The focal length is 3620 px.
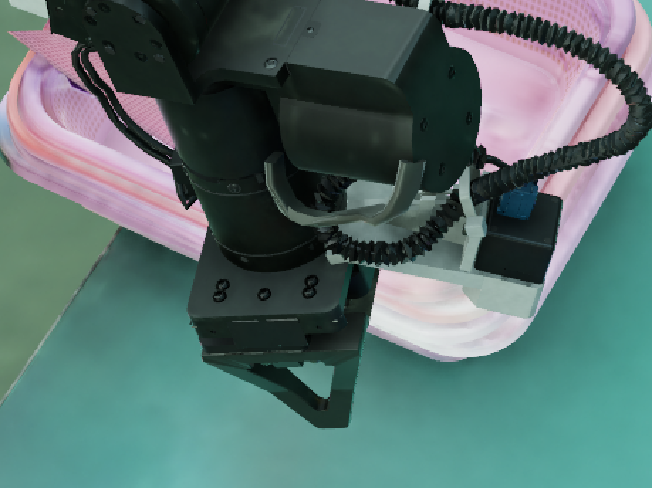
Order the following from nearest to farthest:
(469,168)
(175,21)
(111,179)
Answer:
(175,21), (469,168), (111,179)

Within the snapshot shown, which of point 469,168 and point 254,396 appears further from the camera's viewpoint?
point 254,396

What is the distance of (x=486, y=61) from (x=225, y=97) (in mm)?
467

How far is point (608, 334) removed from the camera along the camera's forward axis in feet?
5.90

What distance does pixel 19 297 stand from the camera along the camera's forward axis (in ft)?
8.73

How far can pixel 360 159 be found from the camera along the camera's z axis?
4.505 ft

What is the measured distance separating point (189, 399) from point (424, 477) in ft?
0.41

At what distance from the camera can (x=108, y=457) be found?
1.77m

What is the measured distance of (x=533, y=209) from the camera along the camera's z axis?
4.768 feet

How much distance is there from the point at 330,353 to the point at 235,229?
0.07 m

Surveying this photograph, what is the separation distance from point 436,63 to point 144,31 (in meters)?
0.11

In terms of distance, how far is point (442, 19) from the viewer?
1369 mm

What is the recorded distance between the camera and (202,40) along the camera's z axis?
1.35 m

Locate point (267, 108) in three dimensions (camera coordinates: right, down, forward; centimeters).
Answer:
(-2.3, -5.3, 140.4)

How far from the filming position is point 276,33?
1373 millimetres

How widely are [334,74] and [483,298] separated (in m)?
0.16

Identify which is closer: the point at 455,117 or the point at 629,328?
the point at 455,117

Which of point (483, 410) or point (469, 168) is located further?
point (483, 410)

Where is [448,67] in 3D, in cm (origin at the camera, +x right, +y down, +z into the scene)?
(4.6, -6.7, 137.2)

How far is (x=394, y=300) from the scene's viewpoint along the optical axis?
170.2 centimetres

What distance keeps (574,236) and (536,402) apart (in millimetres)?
88

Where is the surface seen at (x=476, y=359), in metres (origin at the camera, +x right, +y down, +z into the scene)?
(0.075, 0.057, 1.793)

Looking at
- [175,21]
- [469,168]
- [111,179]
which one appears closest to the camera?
[175,21]
